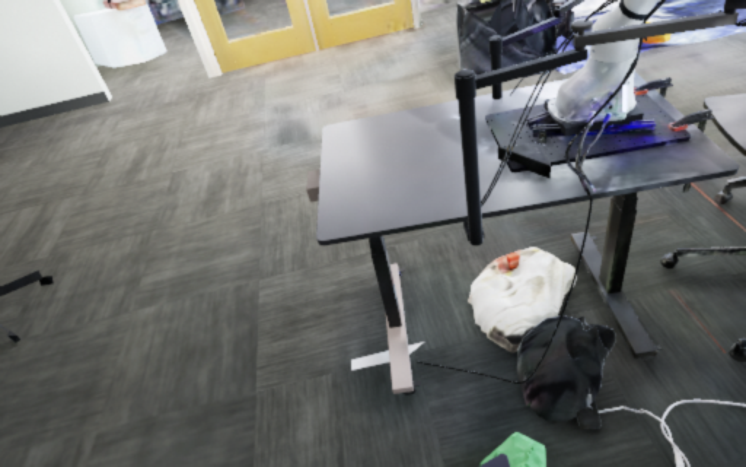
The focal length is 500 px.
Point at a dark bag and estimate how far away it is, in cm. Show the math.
Location: (582, 362)
Endpoints: (558, 421), (576, 318)
Apparent span = √((576 − 558)² + (421 − 318)²) = 105 px
Physical span ≈ 34.6 cm
Distance = focal length × physical span ÷ apparent span = 500 × 34.6 ÷ 105 = 164.8 cm
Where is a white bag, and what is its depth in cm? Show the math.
Location: (544, 279)
Endpoints: (481, 327), (557, 259)
Apparent span = √((557 − 481)² + (327 − 259)²) = 102 px
Physical span ≈ 41.1 cm
Distance = focal length × physical span ÷ apparent span = 500 × 41.1 ÷ 102 = 201.5 cm
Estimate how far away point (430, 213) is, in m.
1.25
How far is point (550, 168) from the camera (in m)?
1.25
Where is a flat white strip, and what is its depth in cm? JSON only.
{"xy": [364, 361], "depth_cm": 188.6}
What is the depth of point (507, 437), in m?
1.57
